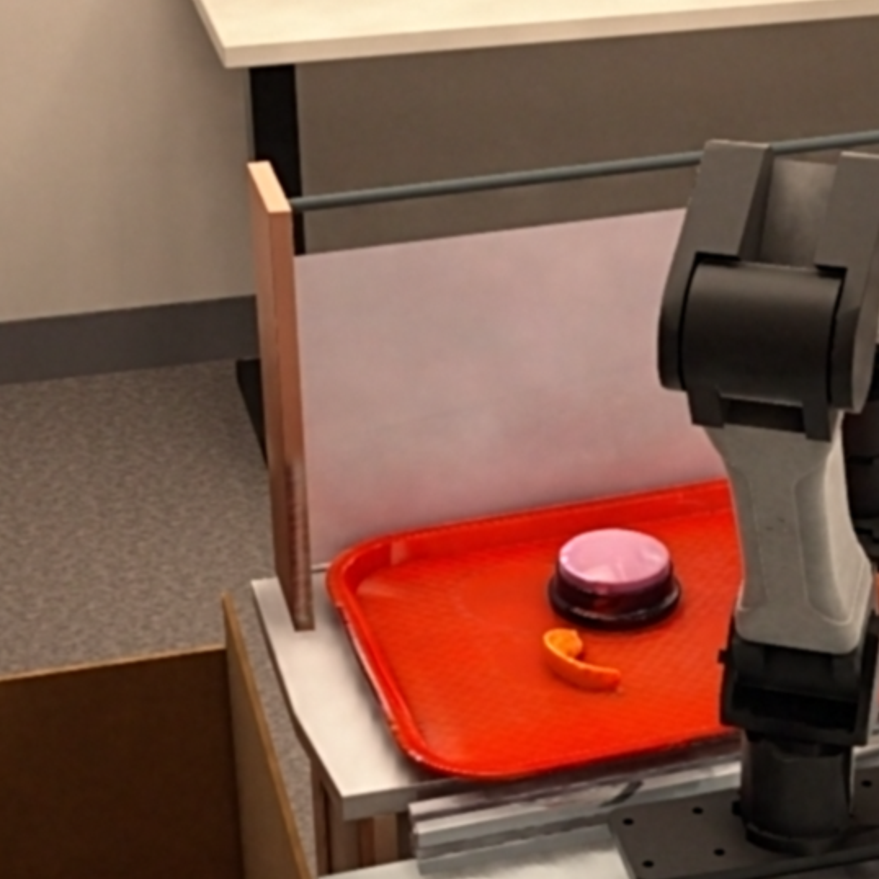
Input: To pick up the pink button seen at (593, 593), how wide is it across? Reply in plain English.
Output: 9 cm
Input: What's the depth of the orange curved slice in this frame? Reply in plain English.
Output: Its depth is about 145 cm.
